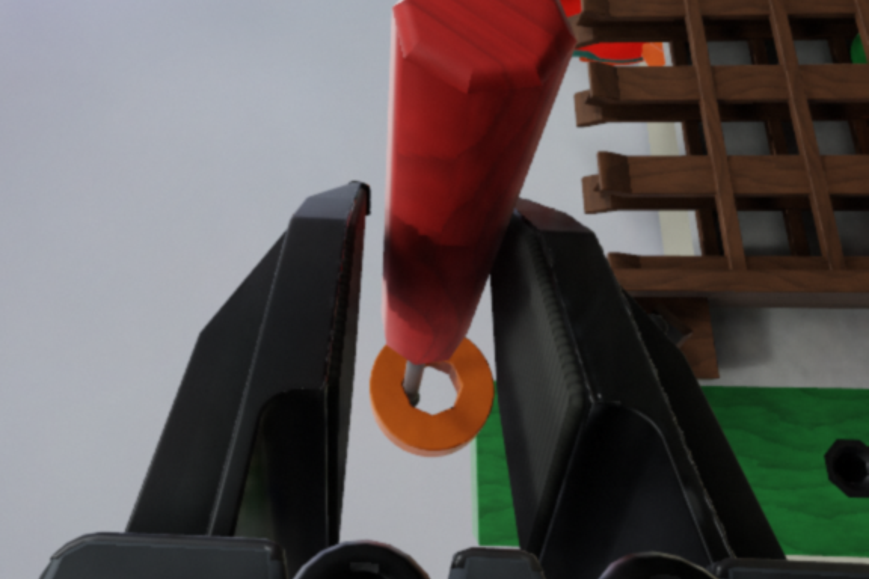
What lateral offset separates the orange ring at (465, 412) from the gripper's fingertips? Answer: right 10 mm
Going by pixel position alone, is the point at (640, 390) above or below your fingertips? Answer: below
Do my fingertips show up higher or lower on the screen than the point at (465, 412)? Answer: higher
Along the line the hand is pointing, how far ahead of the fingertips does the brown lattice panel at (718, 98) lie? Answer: 125 mm
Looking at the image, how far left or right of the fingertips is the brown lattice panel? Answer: right 103 mm
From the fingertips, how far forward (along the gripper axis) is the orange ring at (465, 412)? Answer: 15 mm
